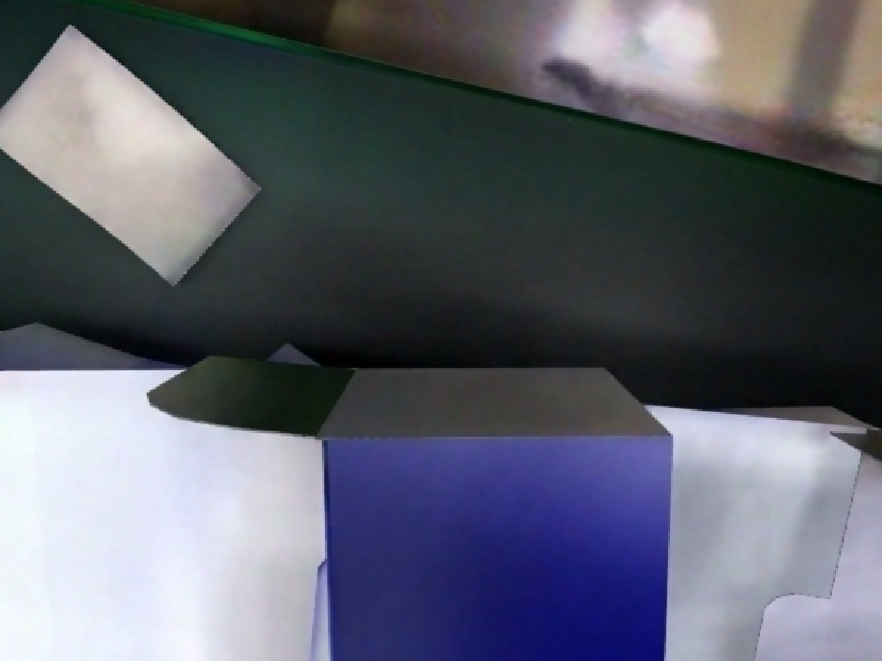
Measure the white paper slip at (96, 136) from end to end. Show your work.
Actual span ≈ 6.9 cm
Edge pixels: (26, 78), (217, 235)
Span in pixels = √((217 − 26)² + (235 − 78)²) = 247 px
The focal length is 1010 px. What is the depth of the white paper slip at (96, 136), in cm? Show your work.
Distance from the camera = focal length × actual span ÷ span in pixels = 1010 × 6.9 ÷ 247 = 28.2 cm
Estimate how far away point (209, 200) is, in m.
0.29
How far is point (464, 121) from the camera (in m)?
0.29
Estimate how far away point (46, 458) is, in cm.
23.2
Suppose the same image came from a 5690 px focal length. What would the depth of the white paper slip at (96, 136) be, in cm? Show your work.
Distance from the camera = focal length × actual span ÷ span in pixels = 5690 × 6.9 ÷ 247 = 159.0 cm
